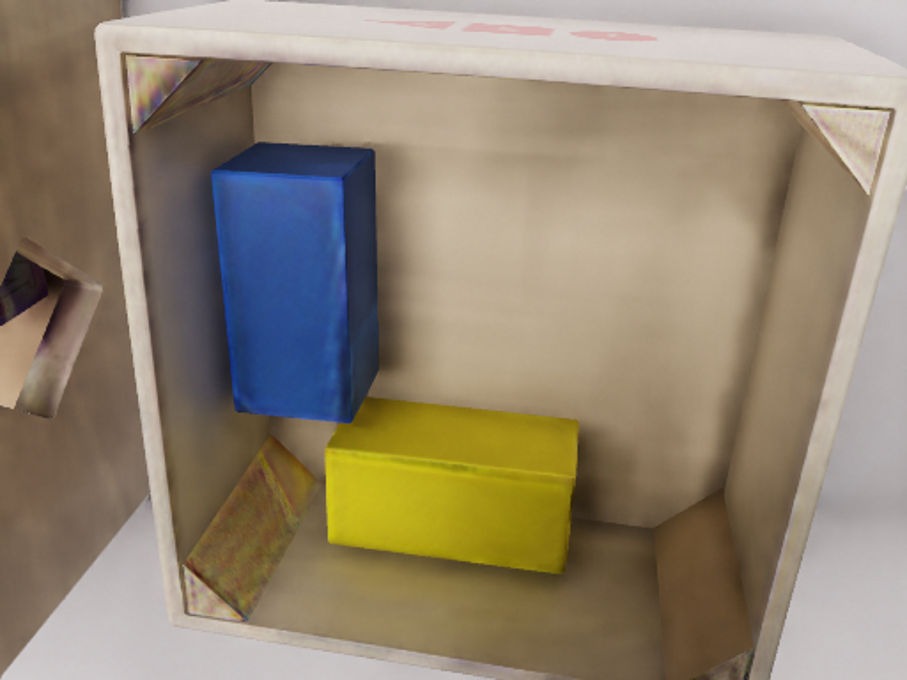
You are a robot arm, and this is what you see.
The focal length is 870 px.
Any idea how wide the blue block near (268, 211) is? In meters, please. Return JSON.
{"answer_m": 0.038}
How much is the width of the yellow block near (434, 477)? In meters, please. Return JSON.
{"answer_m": 0.038}
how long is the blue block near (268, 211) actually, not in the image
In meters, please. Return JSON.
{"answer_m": 0.063}
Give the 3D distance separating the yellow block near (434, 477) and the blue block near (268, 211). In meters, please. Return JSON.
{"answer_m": 0.072}
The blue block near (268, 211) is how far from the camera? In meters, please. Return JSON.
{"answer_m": 0.182}
